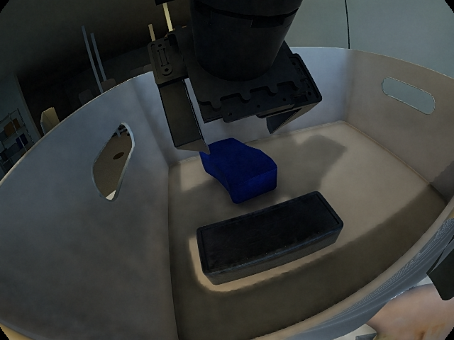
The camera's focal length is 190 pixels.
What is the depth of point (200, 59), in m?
0.106
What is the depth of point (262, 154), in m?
0.238
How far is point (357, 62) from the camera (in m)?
0.248
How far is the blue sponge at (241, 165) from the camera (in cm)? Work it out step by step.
Real span: about 6.7 cm
Opposite edges: (221, 184), (259, 149)
Span in the image = sqrt((259 - 221)^2 + (184 - 149)^2) = 52 px
Distance from the camera = focal length * real span / span in the image = 190 * 6.7 / 52 = 24.5 cm
